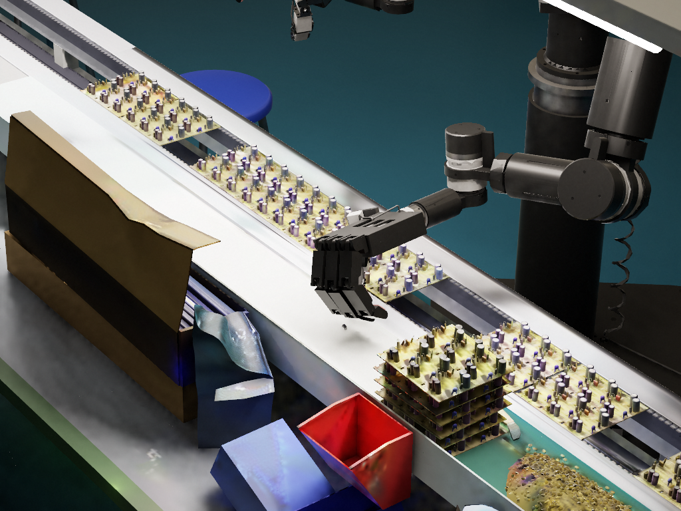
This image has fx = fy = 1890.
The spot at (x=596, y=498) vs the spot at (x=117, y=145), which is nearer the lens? spot at (x=596, y=498)
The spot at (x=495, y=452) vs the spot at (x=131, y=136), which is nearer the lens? spot at (x=495, y=452)
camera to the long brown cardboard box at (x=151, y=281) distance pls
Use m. 3.06
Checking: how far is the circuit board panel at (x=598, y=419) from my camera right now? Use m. 2.93
